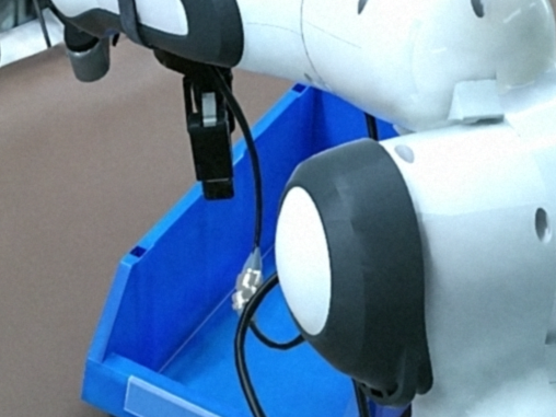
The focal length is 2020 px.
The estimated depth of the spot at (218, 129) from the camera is 1.4 metres.
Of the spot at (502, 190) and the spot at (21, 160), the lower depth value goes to the spot at (502, 190).
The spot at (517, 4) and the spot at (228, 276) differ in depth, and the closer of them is the spot at (517, 4).
